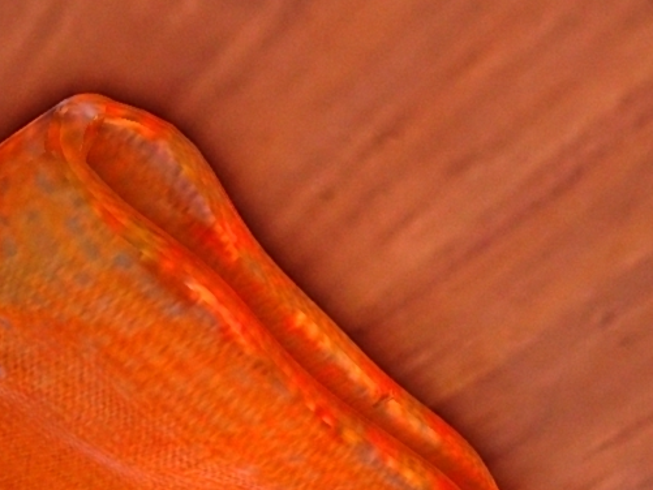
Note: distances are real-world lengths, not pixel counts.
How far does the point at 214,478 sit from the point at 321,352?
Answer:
About 0.019 m, straight-line.
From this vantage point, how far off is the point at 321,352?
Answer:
0.084 m.
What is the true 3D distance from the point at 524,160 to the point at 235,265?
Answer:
About 0.029 m apart.
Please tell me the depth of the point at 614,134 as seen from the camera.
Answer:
0.077 m.
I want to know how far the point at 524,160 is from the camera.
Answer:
The camera is 0.079 m from the point at 524,160.
